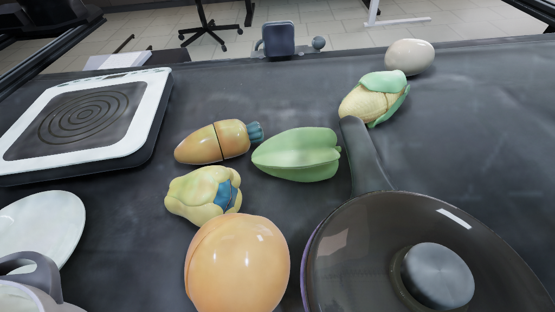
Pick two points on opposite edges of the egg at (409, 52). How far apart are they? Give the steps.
Physical size ≈ 4.2 cm
Edge pixels: (409, 38), (409, 75)
Size in the image = 75 - 38 = 37 px
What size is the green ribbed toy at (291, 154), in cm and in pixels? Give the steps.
Physical size ≈ 7.5 cm
Edge pixels: (252, 154), (340, 154)
Size in the image = 340 - 252 = 88 px
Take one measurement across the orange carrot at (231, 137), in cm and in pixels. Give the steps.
Physical size ≈ 8.4 cm
Edge pixels: (174, 155), (262, 128)
Size in the image = sqrt((262 - 174)^2 + (155 - 128)^2) = 92 px
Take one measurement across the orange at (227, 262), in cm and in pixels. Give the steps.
Physical size ≈ 5.5 cm
Edge pixels: (184, 262), (289, 262)
Size in the image = 289 - 184 = 105 px
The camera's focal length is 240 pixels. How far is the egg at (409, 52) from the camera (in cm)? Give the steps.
Depth = focal length * physical size / size in the image = 240 * 4.2 / 37 = 27.2 cm
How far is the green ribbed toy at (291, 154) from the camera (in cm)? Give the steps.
Depth = focal length * physical size / size in the image = 240 * 7.5 / 88 = 20.5 cm
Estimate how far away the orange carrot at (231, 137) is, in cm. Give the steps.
Depth = focal length * physical size / size in the image = 240 * 8.4 / 92 = 21.9 cm
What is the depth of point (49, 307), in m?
0.112
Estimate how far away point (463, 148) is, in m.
0.223
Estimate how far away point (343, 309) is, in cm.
11.1
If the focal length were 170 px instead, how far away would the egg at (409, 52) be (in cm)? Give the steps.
Depth = focal length * physical size / size in the image = 170 * 4.2 / 37 = 19.3 cm
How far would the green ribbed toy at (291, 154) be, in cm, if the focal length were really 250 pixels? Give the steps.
Depth = focal length * physical size / size in the image = 250 * 7.5 / 88 = 21.3 cm
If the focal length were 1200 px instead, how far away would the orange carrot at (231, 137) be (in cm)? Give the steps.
Depth = focal length * physical size / size in the image = 1200 * 8.4 / 92 = 109.6 cm
